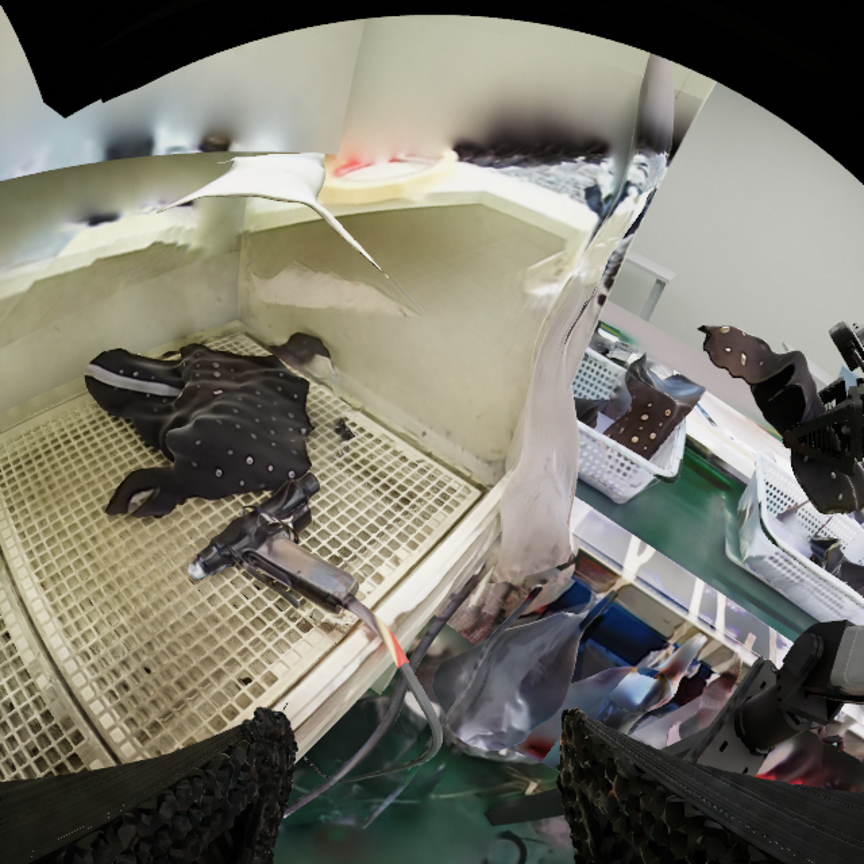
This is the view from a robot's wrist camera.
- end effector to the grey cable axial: 20 centimeters
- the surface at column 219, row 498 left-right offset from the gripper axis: left: 20 centimeters
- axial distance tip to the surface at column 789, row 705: 16 centimeters
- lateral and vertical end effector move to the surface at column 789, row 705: right: 31 centimeters, down: 18 centimeters
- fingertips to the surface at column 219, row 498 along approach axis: 32 centimeters
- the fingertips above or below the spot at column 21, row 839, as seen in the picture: above
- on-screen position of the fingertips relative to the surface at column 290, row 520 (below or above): below
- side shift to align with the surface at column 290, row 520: left: 12 centimeters
